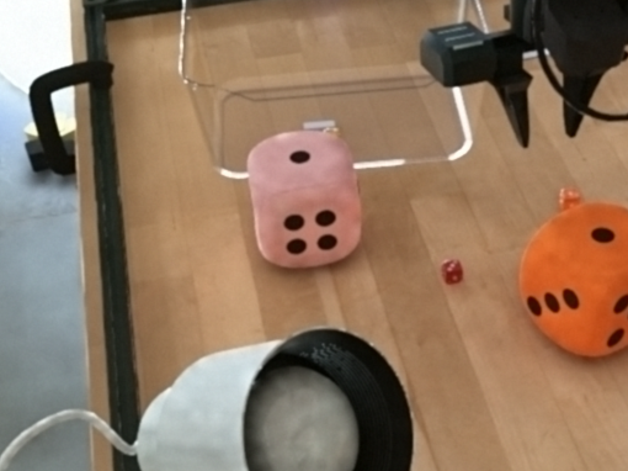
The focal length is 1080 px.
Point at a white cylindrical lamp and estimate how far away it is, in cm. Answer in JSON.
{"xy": [314, 464], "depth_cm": 56.0}
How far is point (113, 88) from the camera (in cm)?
105.2
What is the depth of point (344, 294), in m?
0.84
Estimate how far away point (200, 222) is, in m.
0.91
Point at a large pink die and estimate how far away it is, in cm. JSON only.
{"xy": [314, 204], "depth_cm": 80.9}
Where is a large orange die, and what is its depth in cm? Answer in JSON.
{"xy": [619, 275], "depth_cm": 72.3}
